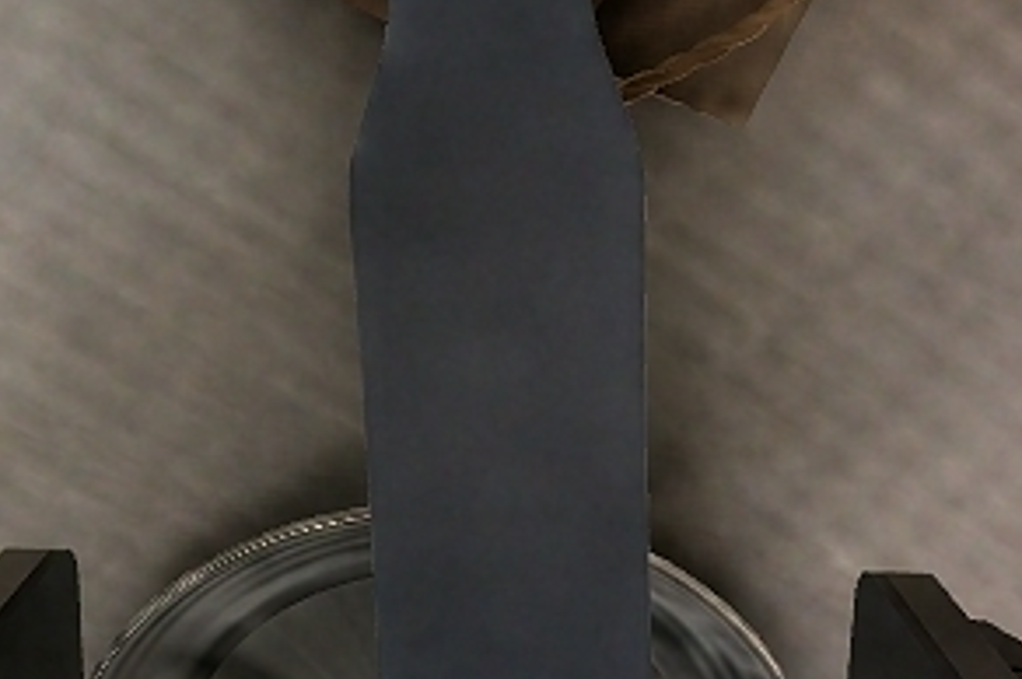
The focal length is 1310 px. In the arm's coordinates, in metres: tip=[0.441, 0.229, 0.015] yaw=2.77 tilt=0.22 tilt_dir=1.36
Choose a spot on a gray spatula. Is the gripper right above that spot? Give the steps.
Gray spatula: pixel (474, 467)
Where the gripper would land: (460, 496)
Error right in the picture ~ 0.002 m
Error up in the picture ~ 0.004 m
Picture right, in the arm's axes = (cos(yaw), sin(yaw)) = (cos(2.77), sin(2.77)) = (-0.932, 0.363)
Picture up, in the arm's axes = (-sin(yaw), cos(yaw)) = (-0.363, -0.932)
Move = error right * picture right + error up * picture up = 0.002 * (-0.932, 0.363) + 0.004 * (-0.363, -0.932) = (-0.003, -0.003) m
Goal = tip + move = (0.441, 0.229) + (-0.003, -0.003) = (0.438, 0.226) m
Distance to move = sqrt((-0.003)**2 + (-0.003)**2) = 0.004 m
Lined up (within 0.02 m)? 0.004 < 0.02, so yes
